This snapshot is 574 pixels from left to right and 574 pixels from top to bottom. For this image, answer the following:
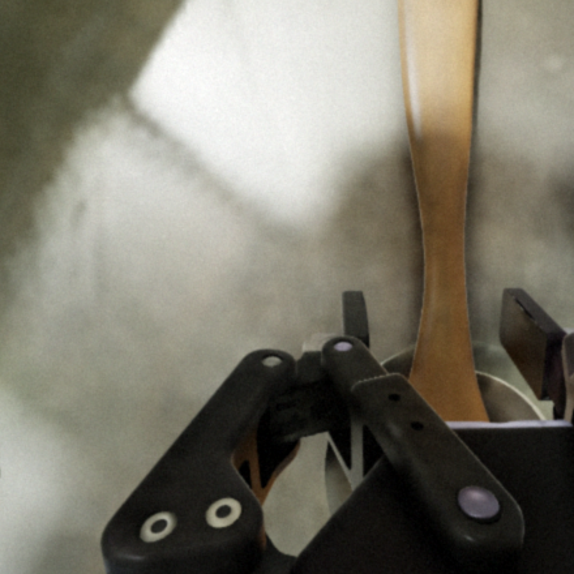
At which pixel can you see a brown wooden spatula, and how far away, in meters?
(424, 18), 0.175 meters

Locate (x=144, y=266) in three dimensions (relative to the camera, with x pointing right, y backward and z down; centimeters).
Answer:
(-6.0, -20.4, -1.0)

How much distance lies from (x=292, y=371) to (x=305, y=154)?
0.11 metres

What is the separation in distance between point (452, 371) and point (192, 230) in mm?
122

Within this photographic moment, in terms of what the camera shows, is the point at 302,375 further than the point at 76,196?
No

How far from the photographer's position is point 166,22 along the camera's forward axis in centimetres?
20.3

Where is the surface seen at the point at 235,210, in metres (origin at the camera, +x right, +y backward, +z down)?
(-0.022, -0.198, -0.034)

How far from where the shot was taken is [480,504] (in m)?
0.07

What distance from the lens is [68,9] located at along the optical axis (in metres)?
0.21

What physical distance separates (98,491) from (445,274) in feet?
0.55

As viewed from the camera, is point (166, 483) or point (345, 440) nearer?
point (166, 483)

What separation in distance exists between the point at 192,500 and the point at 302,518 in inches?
5.02

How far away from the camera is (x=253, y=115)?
19.7 cm

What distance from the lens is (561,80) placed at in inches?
6.85

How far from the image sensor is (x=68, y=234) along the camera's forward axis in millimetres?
209

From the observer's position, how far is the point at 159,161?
0.667 ft

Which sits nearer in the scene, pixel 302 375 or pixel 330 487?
pixel 302 375

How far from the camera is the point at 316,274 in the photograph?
192 mm
